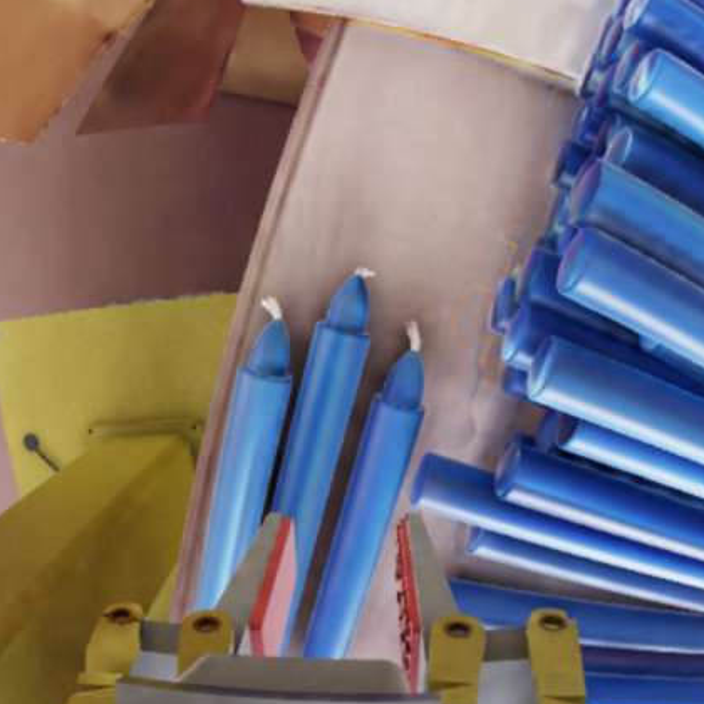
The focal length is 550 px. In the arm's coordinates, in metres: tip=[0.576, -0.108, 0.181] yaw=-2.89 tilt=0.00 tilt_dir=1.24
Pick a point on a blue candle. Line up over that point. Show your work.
Blue candle: at (569, 376)
Going straight down, the gripper lands at: (353, 455)
Gap right in the image ≈ 0.072 m
Gap up in the image ≈ 0.051 m
Image right, in the arm's axes = (cos(yaw), sin(yaw)) = (cos(-2.89), sin(-2.89)) = (-0.969, -0.249)
Image up, in the arm's axes = (-sin(yaw), cos(yaw)) = (0.249, -0.969)
Move = gap right × image right + gap up × image up = 0.072 × (-0.969, -0.249) + 0.051 × (0.249, -0.969) = (-0.057, -0.067) m
New position = tip + move = (0.576, -0.108) + (-0.057, -0.067) = (0.519, -0.175) m
Distance to move = √((-0.057)² + (-0.067)²) = 0.088 m
Lined up to begin with (within 0.02 m)? 0.088 ≥ 0.02, so no
